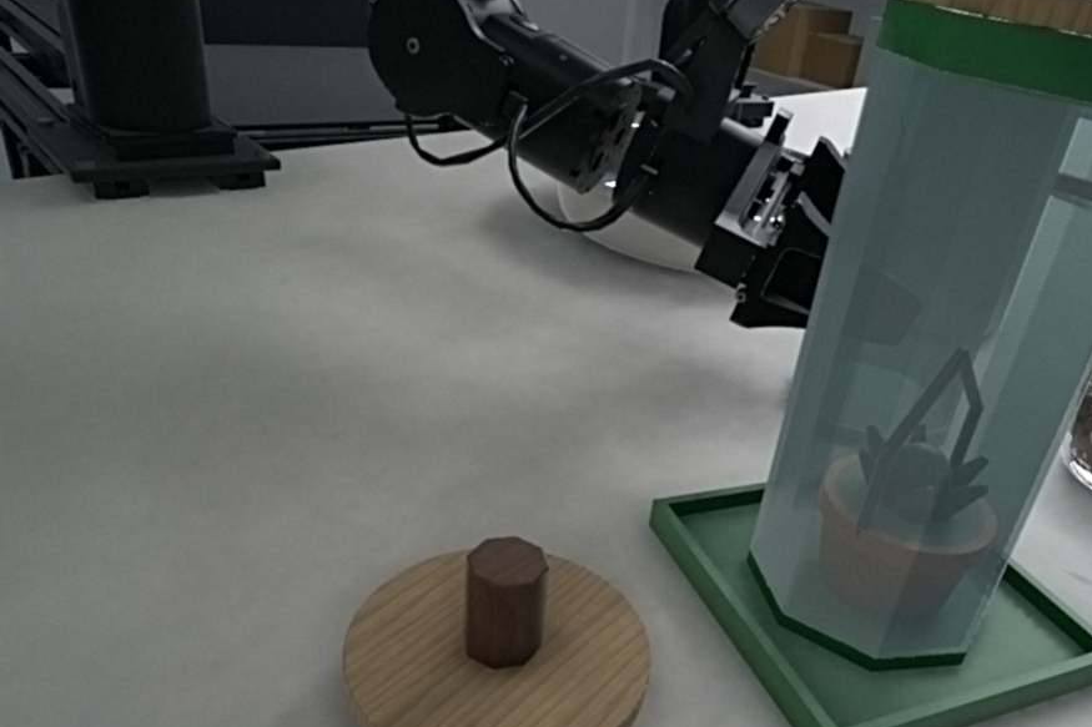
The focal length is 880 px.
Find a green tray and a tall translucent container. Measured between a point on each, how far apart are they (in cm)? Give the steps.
Green tray: at (1047, 657), depth ~ 28.8 cm
Tall translucent container: at (995, 211), depth ~ 20.2 cm
Offset in the image plane ~ 13.4 cm
Depth offset = 28.8 - 20.2 = 8.6 cm
Distance = sqrt(offset in the image plane**2 + depth offset**2) = sqrt(13.4**2 + 8.6**2) = 15.9 cm
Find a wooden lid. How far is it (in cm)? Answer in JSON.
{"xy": [516, 712], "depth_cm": 21.9}
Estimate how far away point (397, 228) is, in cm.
56.2
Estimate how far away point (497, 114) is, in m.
0.39
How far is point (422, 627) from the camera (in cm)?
23.9
